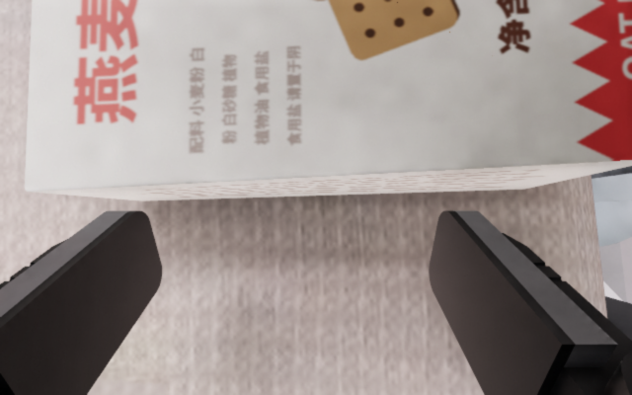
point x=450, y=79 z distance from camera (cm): 7
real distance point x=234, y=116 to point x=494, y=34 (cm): 6
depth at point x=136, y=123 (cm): 7
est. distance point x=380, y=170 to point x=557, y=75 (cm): 5
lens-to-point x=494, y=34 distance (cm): 7
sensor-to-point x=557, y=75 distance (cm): 7
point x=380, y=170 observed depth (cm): 7
